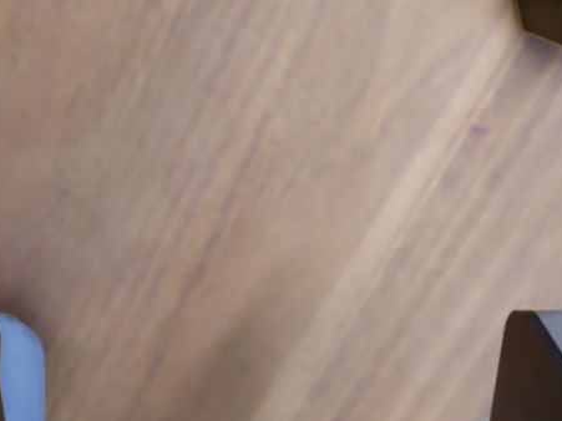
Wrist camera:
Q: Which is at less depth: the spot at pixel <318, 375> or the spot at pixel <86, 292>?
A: That's the spot at pixel <86, 292>.
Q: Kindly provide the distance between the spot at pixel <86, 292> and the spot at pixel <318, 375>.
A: Straight line: 7.1 centimetres.
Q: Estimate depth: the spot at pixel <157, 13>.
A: About 16.6 centimetres from the camera.
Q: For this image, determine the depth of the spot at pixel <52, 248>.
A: Its depth is about 18.2 centimetres.
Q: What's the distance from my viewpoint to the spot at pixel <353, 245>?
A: Estimated at 20.7 centimetres.
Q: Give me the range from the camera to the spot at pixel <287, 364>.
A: That's 21.8 centimetres.
